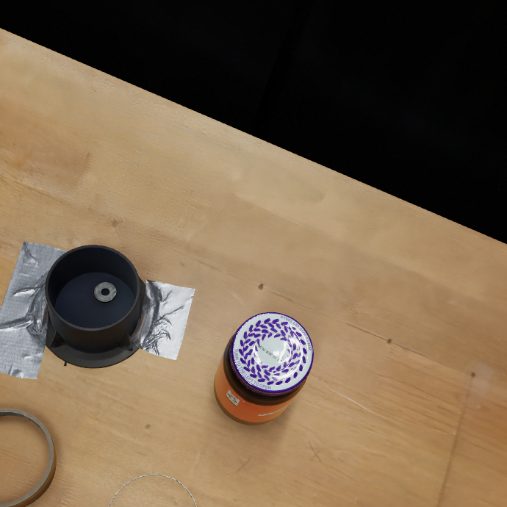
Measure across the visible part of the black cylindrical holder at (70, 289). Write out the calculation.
Real size: about 11.3 cm
Edge pixels: (95, 244), (95, 368)
Size in pixels = 368 - 244 = 124 px
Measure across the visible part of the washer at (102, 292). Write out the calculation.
Real size: about 2.1 cm
Edge pixels: (93, 292), (116, 292)
Size in pixels = 116 - 93 = 23 px
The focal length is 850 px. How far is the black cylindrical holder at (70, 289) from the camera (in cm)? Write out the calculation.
Depth = focal length * real size / size in pixels = 850 * 11.3 / 124 = 77.5 cm
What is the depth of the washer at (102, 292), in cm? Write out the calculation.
Depth = focal length * real size / size in pixels = 850 * 2.1 / 23 = 77.6 cm
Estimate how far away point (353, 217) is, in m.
0.864
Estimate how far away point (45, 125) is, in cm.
84.6
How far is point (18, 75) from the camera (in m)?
0.860
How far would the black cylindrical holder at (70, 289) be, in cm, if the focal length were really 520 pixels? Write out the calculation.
Depth = focal length * real size / size in pixels = 520 * 11.3 / 124 = 47.4 cm
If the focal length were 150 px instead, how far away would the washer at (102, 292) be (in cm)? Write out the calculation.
Depth = focal length * real size / size in pixels = 150 * 2.1 / 23 = 13.7 cm
